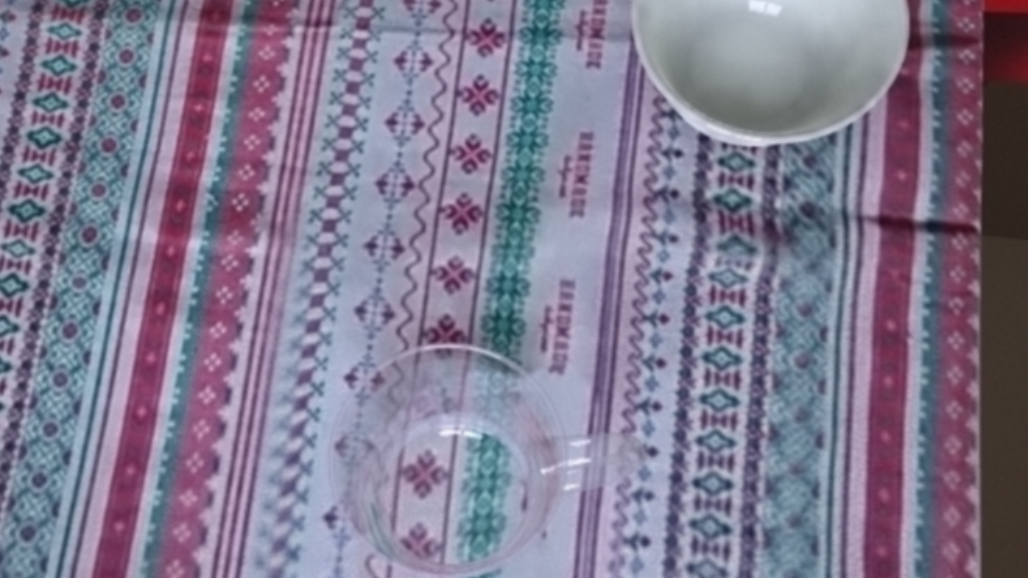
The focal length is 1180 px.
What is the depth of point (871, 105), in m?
0.452
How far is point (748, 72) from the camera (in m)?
0.510
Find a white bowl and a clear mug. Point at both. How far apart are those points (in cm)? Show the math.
White bowl: at (793, 31), depth ≈ 51.0 cm
Clear mug: at (483, 454), depth ≈ 46.9 cm
Gap across the image ≈ 22.6 cm
Depth gap = 51.0 - 46.9 = 4.1 cm
Straight-line distance = sqrt(gap across the image^2 + depth gap^2) = sqrt(22.6^2 + 4.1^2) = 23.0 cm
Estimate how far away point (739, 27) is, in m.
0.514
